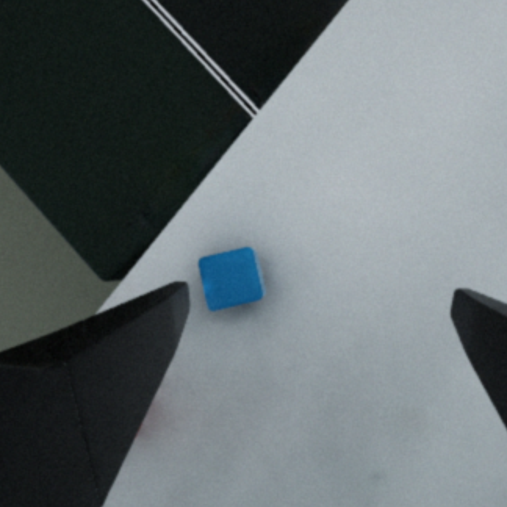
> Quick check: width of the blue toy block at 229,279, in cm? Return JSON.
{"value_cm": 2.7}
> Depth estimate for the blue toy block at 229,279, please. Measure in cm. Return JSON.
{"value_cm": 15.8}
